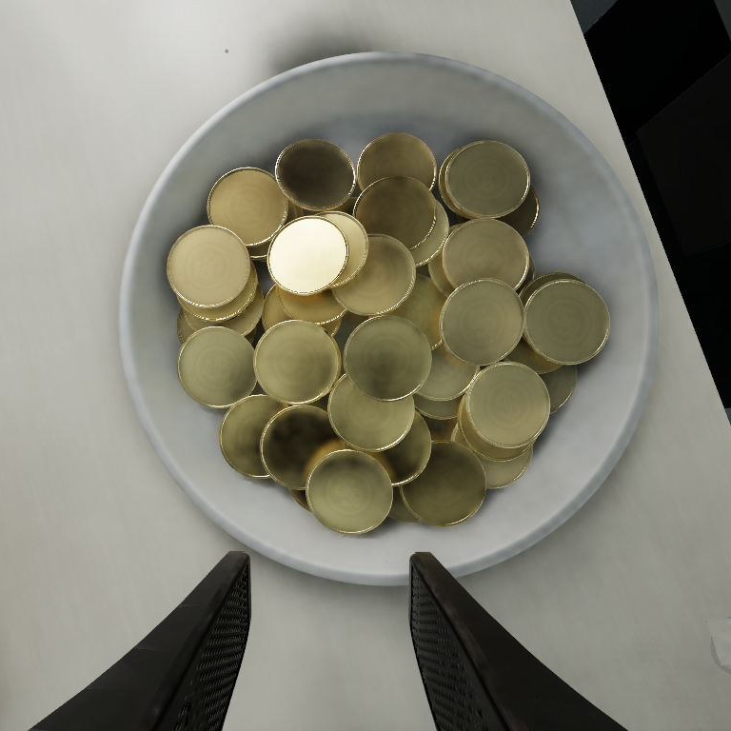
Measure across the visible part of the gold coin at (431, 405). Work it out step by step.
Real size ≈ 1.8 cm
Opposite edges: (414, 406), (458, 405)
Size in the image = sqrt((458 - 414)^2 + (406 - 405)^2) = 44 px
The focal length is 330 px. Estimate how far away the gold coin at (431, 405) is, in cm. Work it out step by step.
Depth = focal length * real size / size in the image = 330 * 1.8 / 44 = 13.5 cm
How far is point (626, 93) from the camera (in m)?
0.32
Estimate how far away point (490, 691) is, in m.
0.05
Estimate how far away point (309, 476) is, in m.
0.13
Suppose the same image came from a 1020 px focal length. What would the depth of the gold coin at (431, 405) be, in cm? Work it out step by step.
Depth = focal length * real size / size in the image = 1020 * 1.8 / 44 = 41.7 cm
